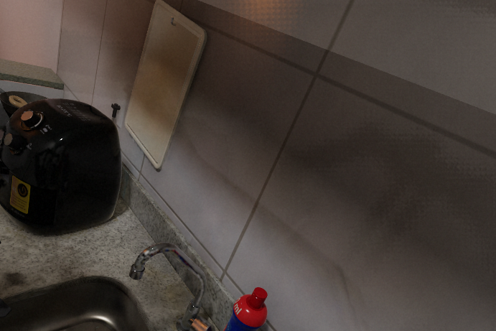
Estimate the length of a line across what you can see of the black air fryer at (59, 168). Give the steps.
Actual size ≈ 35.4 cm
Edge pixels: (55, 234), (65, 99)
Apparent size = √((65 − 55)² + (234 − 99)²) = 135 px
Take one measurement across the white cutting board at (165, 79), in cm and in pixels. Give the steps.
Actual size ≈ 38.6 cm
Edge pixels: (146, 155), (182, 14)
Apparent size = √((182 − 146)² + (155 − 14)²) = 146 px
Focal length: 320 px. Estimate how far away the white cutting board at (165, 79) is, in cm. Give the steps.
Depth = focal length × actual size ÷ apparent size = 320 × 38.6 ÷ 146 = 84.6 cm
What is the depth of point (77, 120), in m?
0.764
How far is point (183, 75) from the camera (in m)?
0.784
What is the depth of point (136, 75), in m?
0.950
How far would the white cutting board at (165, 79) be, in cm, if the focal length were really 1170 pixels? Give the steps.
Depth = focal length × actual size ÷ apparent size = 1170 × 38.6 ÷ 146 = 309.3 cm
